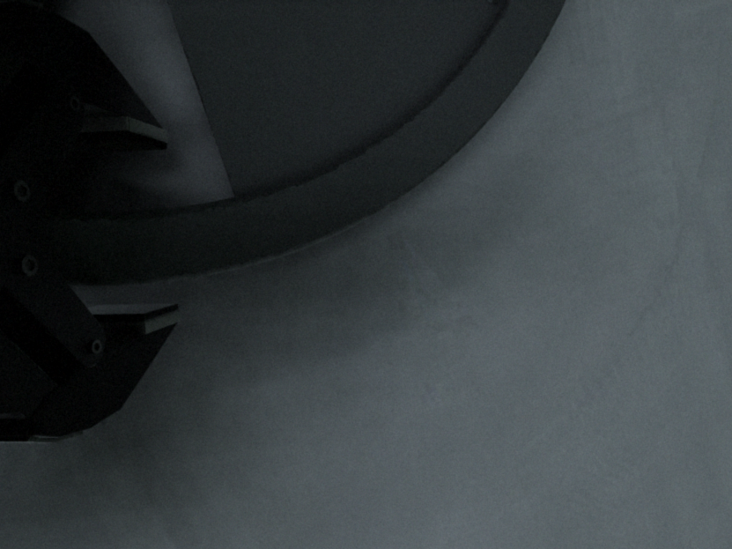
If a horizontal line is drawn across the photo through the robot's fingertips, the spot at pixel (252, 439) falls below it.
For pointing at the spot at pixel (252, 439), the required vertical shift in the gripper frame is down.
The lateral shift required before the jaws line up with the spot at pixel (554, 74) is 0.13 meters right.
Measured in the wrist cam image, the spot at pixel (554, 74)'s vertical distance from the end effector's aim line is 0.06 meters up.
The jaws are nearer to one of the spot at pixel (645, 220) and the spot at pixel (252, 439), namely the spot at pixel (252, 439).
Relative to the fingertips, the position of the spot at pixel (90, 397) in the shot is lower.
